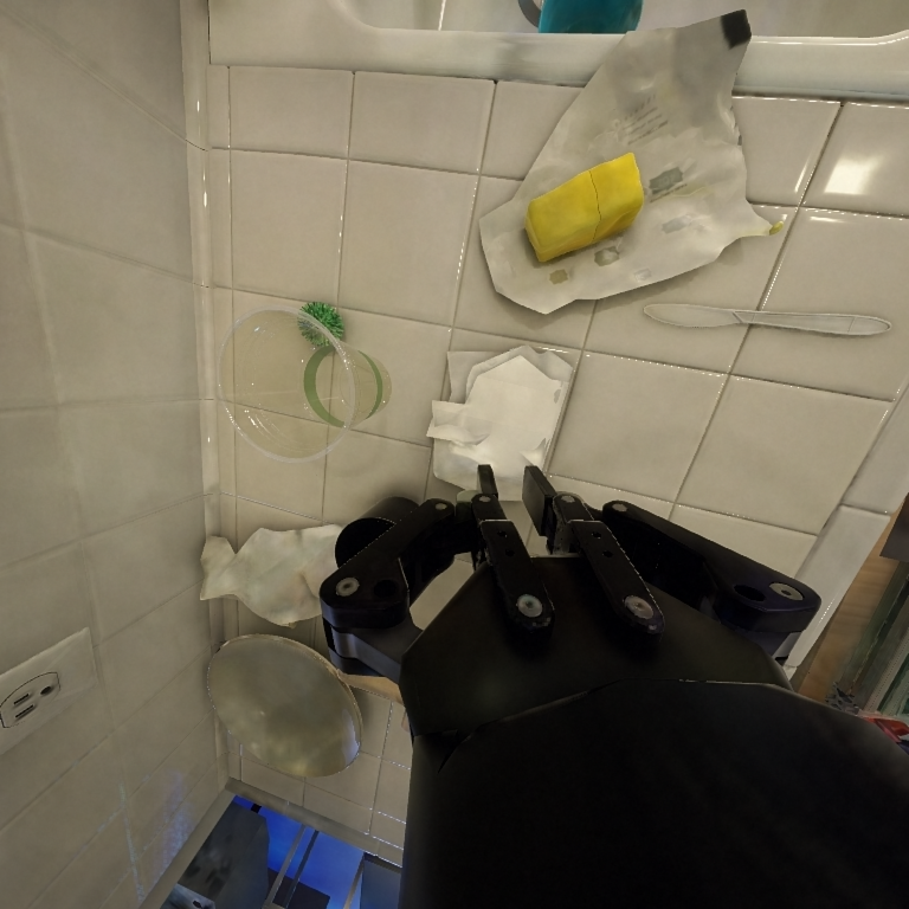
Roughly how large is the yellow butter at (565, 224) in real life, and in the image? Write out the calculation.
Actual size ≈ 4.2 cm
Opposite edges: (553, 190), (575, 249)
Apparent size = √((575 − 553)² + (249 − 190)²) = 63 px
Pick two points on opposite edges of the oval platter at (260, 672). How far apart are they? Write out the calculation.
Actual size ≈ 21.9 cm
Opposite edges: (224, 643), (348, 766)
Apparent size = √((348 − 224)² + (766 − 643)²) = 175 px
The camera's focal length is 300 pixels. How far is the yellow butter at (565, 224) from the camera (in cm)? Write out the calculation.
Distance = focal length × actual size / apparent size = 300 × 4.2 / 63 = 20.0 cm
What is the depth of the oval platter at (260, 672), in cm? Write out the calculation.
Distance = focal length × actual size / apparent size = 300 × 21.9 / 175 = 37.5 cm
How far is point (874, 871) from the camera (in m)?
0.023
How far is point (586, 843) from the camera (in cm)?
2.7
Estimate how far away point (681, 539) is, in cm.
10.0
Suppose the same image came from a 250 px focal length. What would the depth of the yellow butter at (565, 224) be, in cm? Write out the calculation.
Distance = focal length × actual size / apparent size = 250 × 4.2 / 63 = 16.7 cm
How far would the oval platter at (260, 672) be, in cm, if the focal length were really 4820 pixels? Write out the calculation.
Distance = focal length × actual size / apparent size = 4820 × 21.9 / 175 = 603.2 cm
